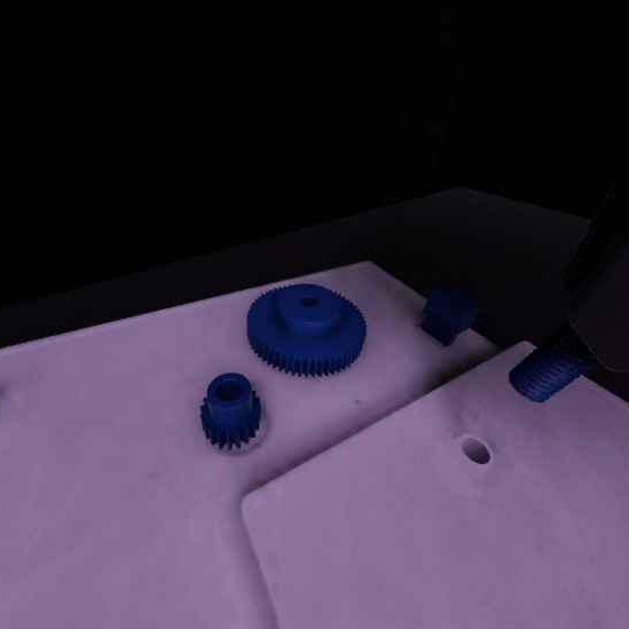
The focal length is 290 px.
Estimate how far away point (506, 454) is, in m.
0.095
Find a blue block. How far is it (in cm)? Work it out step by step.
Position in the image: (445, 315)
Edges: (433, 337), (461, 291)
Size in pixels = √((461 − 433)² + (337 − 291)²) = 54 px
Real size ≈ 2.9 cm
Depth = focal length × real size ÷ size in pixels = 290 × 2.9 ÷ 54 = 15.6 cm
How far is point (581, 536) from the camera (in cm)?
7.8
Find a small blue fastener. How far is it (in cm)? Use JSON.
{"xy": [564, 362], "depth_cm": 5.4}
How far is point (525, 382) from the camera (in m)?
0.060
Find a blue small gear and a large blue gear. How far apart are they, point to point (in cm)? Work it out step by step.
Blue small gear: pixel (238, 410), depth ≈ 9.6 cm
Large blue gear: pixel (295, 329), depth ≈ 13.5 cm
Offset in the image plane ≈ 3.1 cm
Depth offset = 13.5 − 9.6 = 3.9 cm
Distance = √(offset in the image plane² + depth offset²) = √(3.1² + 3.9²) = 5.0 cm
